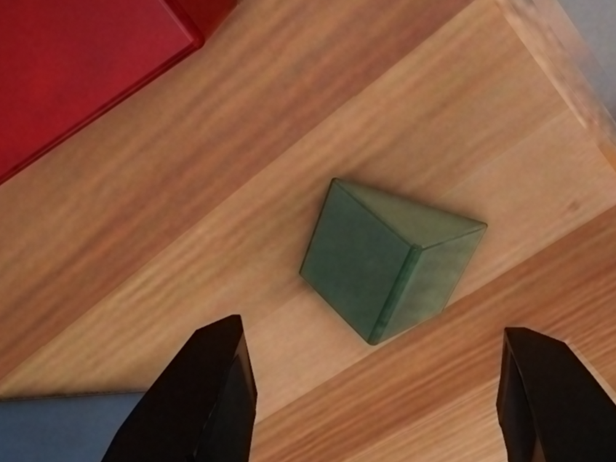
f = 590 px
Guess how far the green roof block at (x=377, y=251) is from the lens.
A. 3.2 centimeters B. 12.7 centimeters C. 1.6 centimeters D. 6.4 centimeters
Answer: B
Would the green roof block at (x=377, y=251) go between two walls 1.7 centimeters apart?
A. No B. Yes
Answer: A
